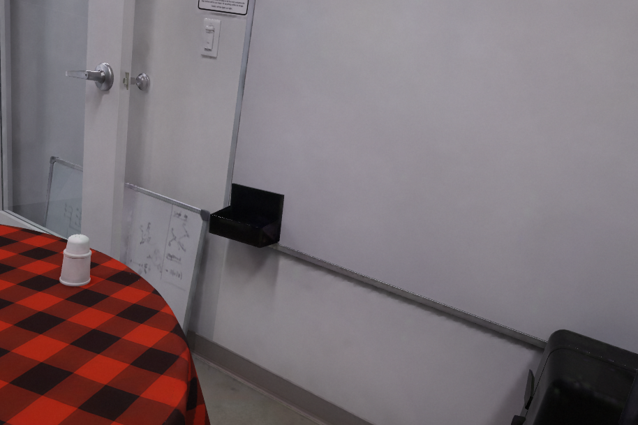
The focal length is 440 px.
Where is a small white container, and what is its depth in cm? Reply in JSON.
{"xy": [72, 272], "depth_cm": 64.6}
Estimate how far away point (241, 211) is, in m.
1.501
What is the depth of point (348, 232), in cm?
134.5
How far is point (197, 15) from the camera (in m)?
1.485
